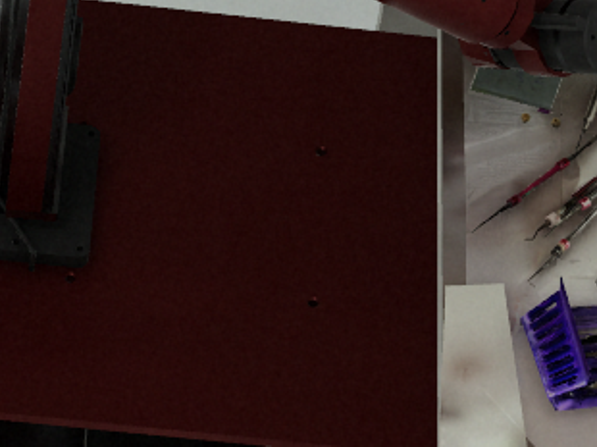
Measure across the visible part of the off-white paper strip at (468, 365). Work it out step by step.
Physical size ≈ 6.1 cm
Endpoints: (442, 365), (515, 365)
Size in pixels = 515 - 442 = 73 px
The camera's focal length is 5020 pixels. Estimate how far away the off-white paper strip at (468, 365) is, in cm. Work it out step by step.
Distance from the camera = focal length * physical size / size in pixels = 5020 * 6.1 / 73 = 419.5 cm
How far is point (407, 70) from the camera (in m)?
4.962
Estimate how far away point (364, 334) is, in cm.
470.7
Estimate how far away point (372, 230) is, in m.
4.802
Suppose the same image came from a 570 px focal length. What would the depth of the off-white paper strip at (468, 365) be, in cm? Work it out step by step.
Distance from the camera = focal length * physical size / size in pixels = 570 * 6.1 / 73 = 47.6 cm
